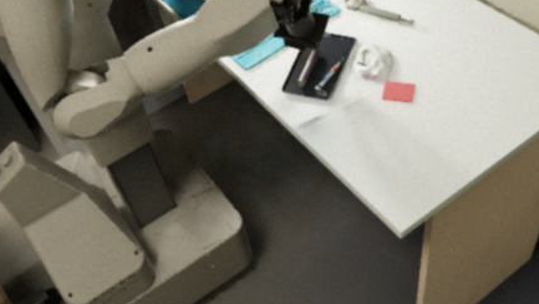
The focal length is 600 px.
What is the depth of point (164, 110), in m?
2.373
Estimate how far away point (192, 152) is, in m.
2.205
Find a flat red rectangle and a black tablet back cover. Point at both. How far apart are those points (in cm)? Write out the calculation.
Flat red rectangle: at (389, 91), depth ≈ 126.0 cm
Black tablet back cover: at (339, 44), depth ≈ 138.2 cm
Difference in the image plane ≈ 14.5 cm
Depth difference = 138.2 − 126.0 = 12.2 cm
Straight-line distance = √(difference in the image plane² + depth difference²) = √(14.5² + 12.2²) = 18.9 cm
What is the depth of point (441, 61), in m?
1.305
